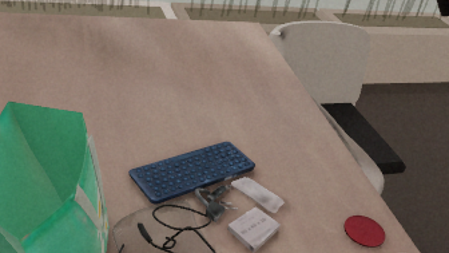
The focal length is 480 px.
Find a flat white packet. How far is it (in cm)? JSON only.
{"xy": [266, 200], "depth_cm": 103.8}
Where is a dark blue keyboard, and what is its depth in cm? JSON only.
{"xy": [165, 172], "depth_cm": 105.4}
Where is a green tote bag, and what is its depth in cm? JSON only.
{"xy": [23, 209], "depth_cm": 77.4}
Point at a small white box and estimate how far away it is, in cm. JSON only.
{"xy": [257, 224], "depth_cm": 97.0}
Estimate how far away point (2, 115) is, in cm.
75.4
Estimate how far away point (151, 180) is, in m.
1.026
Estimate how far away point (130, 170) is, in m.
1.042
